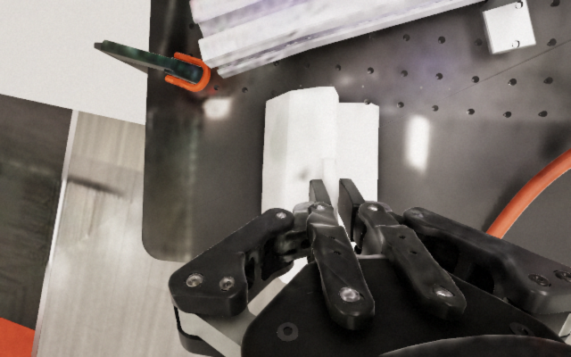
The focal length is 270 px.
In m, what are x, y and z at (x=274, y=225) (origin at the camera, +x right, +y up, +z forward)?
(-0.005, -0.020, 0.114)

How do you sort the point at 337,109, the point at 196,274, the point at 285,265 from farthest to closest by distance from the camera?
the point at 337,109, the point at 285,265, the point at 196,274

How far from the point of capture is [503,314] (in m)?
0.076

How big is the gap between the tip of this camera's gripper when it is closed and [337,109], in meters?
0.055

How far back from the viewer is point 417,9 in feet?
0.654

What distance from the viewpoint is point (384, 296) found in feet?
0.266

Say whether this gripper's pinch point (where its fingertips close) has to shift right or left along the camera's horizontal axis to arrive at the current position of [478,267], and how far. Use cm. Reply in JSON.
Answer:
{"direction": "right", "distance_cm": 5.2}

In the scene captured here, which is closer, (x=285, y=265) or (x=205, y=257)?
(x=205, y=257)

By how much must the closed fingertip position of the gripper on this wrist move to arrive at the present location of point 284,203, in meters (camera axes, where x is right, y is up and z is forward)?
(-0.028, -0.008, 0.034)

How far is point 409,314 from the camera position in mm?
75

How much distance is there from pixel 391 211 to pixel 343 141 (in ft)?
0.383

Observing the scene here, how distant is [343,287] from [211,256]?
0.149 feet

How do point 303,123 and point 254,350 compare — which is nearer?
point 254,350

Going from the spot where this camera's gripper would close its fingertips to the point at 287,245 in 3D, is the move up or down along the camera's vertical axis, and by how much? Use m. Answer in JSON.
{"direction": "down", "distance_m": 0.021}

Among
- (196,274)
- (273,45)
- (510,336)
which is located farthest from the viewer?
(273,45)

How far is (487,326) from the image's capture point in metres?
0.072

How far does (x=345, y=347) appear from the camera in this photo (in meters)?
0.066

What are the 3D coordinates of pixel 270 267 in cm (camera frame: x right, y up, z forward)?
(-0.7, -3.9, 12.2)

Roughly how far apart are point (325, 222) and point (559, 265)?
7.8cm

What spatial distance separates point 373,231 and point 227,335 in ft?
0.220

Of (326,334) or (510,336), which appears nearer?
(510,336)

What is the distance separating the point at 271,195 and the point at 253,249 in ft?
0.419

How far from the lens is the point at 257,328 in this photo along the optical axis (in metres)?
0.070

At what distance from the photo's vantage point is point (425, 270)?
0.083 m

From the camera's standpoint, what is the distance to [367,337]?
0.068 m

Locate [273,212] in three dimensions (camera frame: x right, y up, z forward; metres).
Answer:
(-0.005, -0.015, 0.123)
